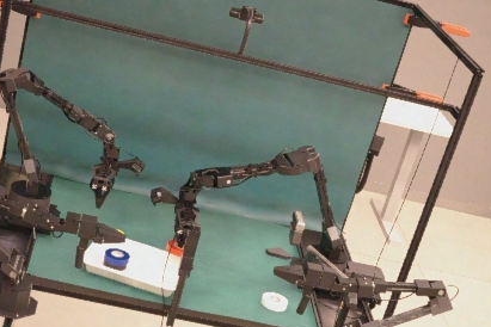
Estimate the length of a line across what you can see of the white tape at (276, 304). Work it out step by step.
Physical size ≈ 7.7 cm
Edges: (261, 297), (286, 305)
Size in the image = √((286 - 261)² + (305 - 297)²) = 26 px
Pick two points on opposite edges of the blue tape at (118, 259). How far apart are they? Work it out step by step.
Physical size ≈ 7.6 cm
Edges: (104, 257), (130, 257)
Size in the image = 130 - 104 = 26 px
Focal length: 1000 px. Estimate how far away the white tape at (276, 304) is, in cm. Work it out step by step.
Depth = focal length · physical size / size in the image = 1000 · 7.7 / 26 = 296.2 cm
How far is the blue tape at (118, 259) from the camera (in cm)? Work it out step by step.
Depth = focal length · physical size / size in the image = 1000 · 7.6 / 26 = 292.3 cm
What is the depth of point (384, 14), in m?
3.234
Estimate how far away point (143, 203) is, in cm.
339.7
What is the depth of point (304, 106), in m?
3.355
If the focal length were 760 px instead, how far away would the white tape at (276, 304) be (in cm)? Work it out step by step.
Depth = focal length · physical size / size in the image = 760 · 7.7 / 26 = 225.1 cm
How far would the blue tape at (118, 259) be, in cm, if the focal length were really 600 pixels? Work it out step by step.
Depth = focal length · physical size / size in the image = 600 · 7.6 / 26 = 175.4 cm
